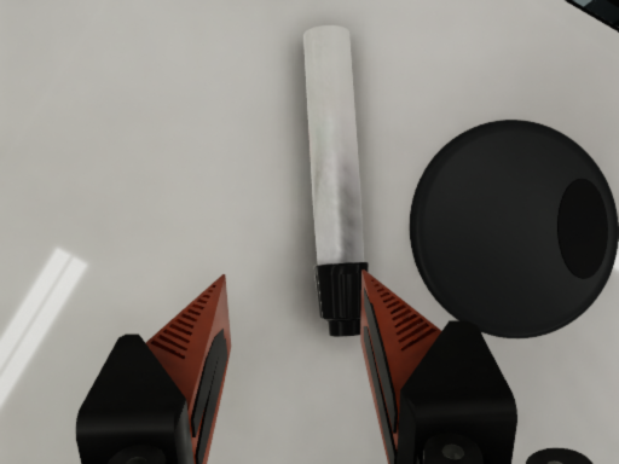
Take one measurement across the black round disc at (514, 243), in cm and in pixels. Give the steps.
Real size ≈ 9.0 cm
Edges: (514, 119), (514, 338)
Size in the image = 338 - 119 = 219 px
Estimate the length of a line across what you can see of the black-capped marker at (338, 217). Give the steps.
Real size ≈ 11.6 cm
Edges: (329, 25), (344, 335)
Size in the image = √((344 - 329)² + (335 - 25)²) = 310 px
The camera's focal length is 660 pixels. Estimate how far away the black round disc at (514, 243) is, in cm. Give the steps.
Distance = focal length × real size / size in the image = 660 × 9.0 / 219 = 27.1 cm
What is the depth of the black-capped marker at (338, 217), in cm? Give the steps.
Distance = focal length × real size / size in the image = 660 × 11.6 / 310 = 24.7 cm
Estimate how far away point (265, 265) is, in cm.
25.9
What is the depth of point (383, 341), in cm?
16.3
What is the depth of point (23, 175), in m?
0.249
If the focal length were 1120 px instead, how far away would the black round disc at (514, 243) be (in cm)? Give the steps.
Distance = focal length × real size / size in the image = 1120 × 9.0 / 219 = 46.0 cm
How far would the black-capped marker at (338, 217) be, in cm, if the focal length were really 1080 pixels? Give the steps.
Distance = focal length × real size / size in the image = 1080 × 11.6 / 310 = 40.4 cm
